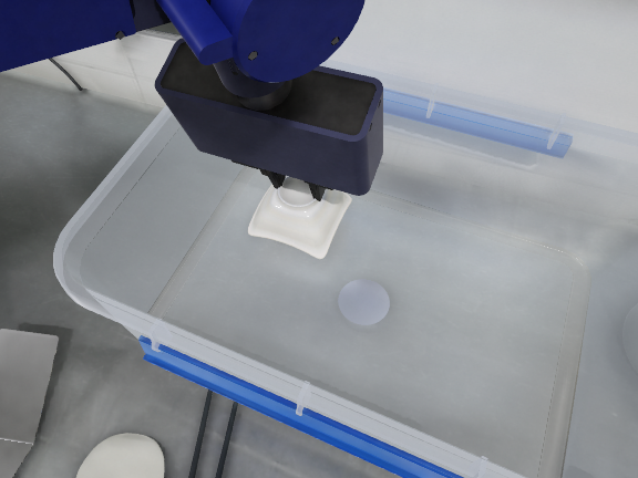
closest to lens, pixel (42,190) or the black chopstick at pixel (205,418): The black chopstick at pixel (205,418).
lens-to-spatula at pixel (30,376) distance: 16.3 in.
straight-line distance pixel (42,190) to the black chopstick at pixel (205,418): 12.9 in.
